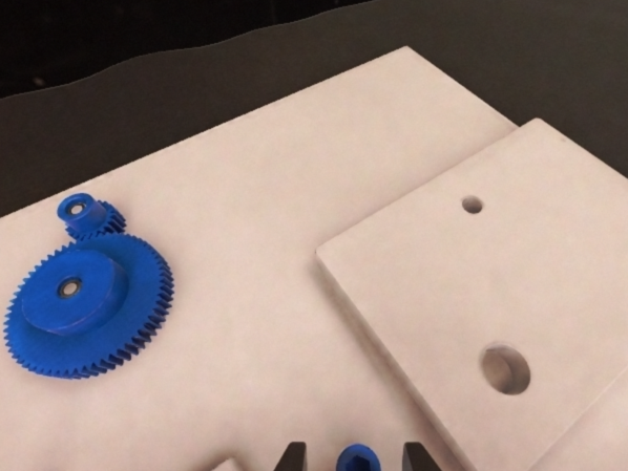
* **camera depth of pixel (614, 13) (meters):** 0.264
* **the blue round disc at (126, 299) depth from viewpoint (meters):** 0.138
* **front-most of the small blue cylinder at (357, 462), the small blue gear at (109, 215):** small blue cylinder
